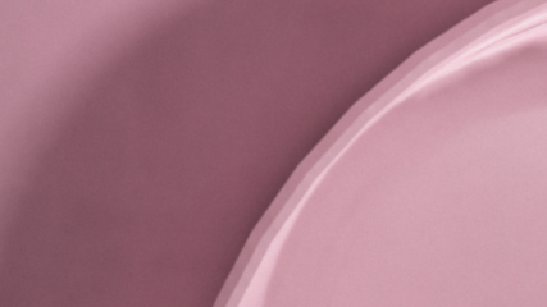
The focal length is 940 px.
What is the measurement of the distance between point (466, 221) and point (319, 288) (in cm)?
2.5

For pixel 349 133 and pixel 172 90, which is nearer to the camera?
pixel 349 133

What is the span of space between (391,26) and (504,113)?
0.86 inches

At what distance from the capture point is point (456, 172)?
0.146 m

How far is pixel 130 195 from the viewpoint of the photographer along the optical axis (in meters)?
0.146

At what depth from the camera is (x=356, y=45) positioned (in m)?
0.146

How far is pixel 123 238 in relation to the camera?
147 mm

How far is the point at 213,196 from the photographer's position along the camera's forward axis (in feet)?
0.483

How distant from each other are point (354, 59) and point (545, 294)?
0.048m

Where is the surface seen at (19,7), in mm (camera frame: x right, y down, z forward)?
(-38, -22, 140)

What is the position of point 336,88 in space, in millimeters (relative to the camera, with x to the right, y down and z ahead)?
(10, -10, 146)

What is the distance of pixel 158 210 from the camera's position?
0.147 m

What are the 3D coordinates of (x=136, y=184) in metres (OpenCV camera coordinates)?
(-0.021, 0.005, 0.146)

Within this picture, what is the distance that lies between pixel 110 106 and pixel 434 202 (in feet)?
0.171

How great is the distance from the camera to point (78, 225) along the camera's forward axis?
14.6cm

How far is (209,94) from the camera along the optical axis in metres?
0.145

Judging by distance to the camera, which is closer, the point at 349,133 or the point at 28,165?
the point at 349,133

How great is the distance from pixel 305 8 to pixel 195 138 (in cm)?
2.6

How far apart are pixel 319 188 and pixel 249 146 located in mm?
15

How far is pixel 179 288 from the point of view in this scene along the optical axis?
0.489 ft
